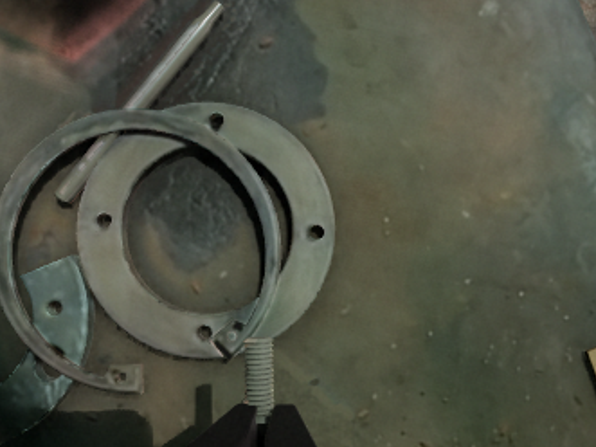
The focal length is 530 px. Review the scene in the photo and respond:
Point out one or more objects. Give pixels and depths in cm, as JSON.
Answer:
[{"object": "steel pin punch", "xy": [200, 29], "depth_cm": 17.7}, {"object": "circlip", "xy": [227, 155], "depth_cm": 17.1}]

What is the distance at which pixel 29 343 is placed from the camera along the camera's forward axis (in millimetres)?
169

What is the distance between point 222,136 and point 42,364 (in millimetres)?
93

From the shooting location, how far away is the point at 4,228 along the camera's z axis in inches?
6.76

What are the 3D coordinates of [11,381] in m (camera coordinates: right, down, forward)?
(-0.087, 0.049, 0.171)

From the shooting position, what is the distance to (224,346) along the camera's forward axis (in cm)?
16.7

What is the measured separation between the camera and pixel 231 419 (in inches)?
3.72

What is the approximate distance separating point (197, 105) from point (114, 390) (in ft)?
0.303

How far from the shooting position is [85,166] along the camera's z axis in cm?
17.5

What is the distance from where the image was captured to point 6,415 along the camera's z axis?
171 millimetres

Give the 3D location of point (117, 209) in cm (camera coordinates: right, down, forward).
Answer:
(-5.6, -0.4, 17.3)

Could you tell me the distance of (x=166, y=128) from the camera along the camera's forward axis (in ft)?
0.564

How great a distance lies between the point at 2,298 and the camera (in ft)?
0.559
